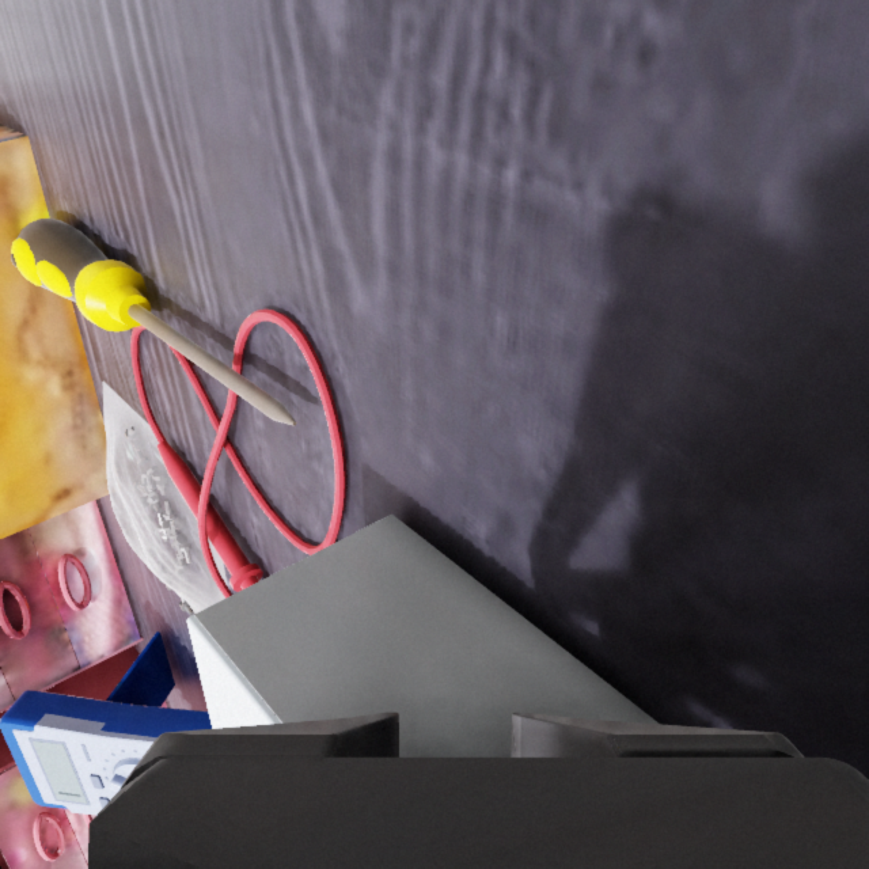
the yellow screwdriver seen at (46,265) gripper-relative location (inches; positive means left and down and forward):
(+6.2, -4.4, +7.4)
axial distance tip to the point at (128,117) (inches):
5.1
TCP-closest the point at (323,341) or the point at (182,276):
point at (323,341)
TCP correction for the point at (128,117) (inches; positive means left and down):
(+4.1, -5.9)
